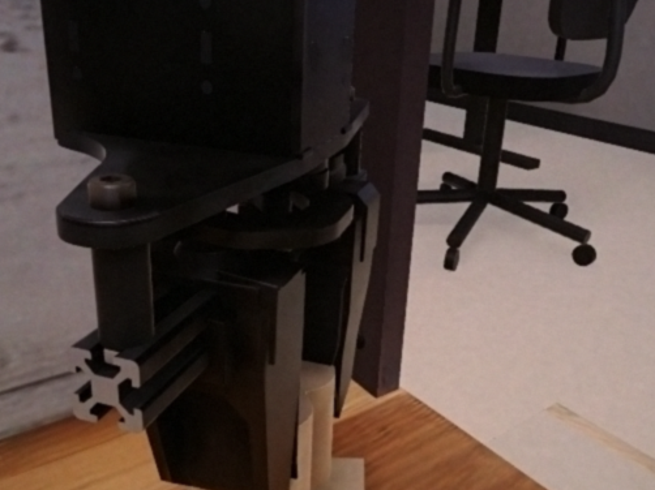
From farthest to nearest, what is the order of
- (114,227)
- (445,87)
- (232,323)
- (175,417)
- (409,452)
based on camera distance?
(445,87)
(409,452)
(175,417)
(232,323)
(114,227)

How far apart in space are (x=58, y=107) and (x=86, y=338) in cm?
4.8

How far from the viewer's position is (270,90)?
3.99 inches

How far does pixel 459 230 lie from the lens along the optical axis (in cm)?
166.3

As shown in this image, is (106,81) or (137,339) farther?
(106,81)

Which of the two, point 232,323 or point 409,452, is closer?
point 232,323

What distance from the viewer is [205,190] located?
8.6 cm

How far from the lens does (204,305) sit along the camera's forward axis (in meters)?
0.10

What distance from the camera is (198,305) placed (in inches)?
3.73

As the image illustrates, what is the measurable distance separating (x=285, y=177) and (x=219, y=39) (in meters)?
0.02

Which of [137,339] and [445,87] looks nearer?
[137,339]

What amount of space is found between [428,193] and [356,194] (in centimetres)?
179.4

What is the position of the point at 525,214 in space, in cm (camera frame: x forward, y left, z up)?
(180.0, -53.4, 8.3)

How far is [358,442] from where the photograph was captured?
0.651 ft

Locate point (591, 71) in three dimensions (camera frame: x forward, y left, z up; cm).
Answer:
(168.2, -67.0, 44.2)

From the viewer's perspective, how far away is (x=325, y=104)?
0.370 feet

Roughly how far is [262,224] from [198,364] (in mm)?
22

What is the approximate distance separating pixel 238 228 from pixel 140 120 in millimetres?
28

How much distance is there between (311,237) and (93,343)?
3.3 centimetres

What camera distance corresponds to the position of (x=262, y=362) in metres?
0.10

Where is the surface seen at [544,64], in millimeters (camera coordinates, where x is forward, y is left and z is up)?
(1772, -579, 482)

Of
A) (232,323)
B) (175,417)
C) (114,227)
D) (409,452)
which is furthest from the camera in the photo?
(409,452)

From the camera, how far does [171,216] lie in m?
0.08
